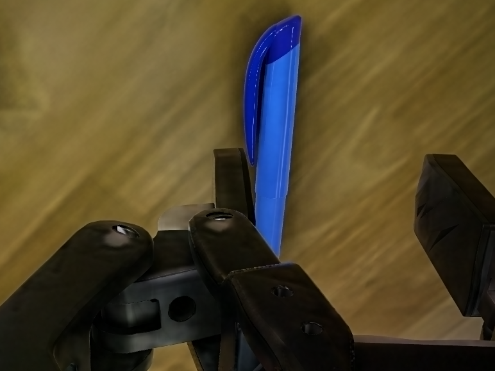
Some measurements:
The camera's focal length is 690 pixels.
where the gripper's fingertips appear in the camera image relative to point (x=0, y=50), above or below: Below.
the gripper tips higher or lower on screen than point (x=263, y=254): Higher.
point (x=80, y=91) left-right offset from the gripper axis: Left by 2.9 inches.
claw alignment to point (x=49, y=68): Left by 3.4 inches and up by 0.2 inches.
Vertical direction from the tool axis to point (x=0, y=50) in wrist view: Up.
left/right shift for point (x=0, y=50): Left by 4.0 inches.
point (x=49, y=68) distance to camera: 9.7 inches.
